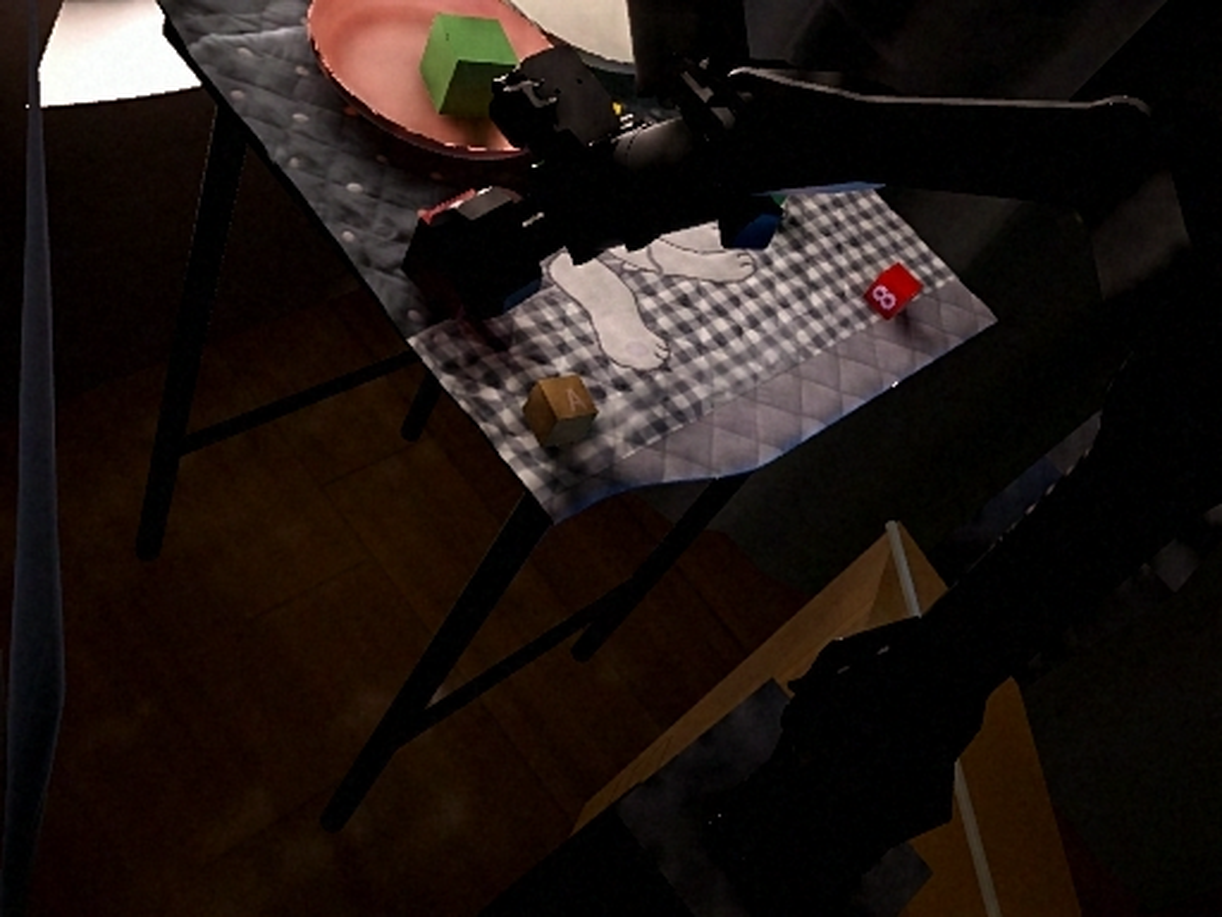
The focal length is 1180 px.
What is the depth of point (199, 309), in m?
1.052
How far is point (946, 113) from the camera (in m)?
0.456
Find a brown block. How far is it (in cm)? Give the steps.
Position in the image: (569, 409)
Edge pixels: (530, 424), (589, 394)
Apparent size = √((589 - 530)² + (424 - 394)²) = 66 px
Real size ≈ 4.1 cm
Distance from the camera = focal length × real size / apparent size = 1180 × 4.1 / 66 = 73.3 cm
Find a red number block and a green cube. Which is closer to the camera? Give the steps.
Red number block: pixel (898, 292), depth ≈ 92.0 cm
Green cube: pixel (454, 65), depth ≈ 82.0 cm
Compare the depths: 82.0 < 92.0
Closer to the camera: green cube
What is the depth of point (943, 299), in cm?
99.0
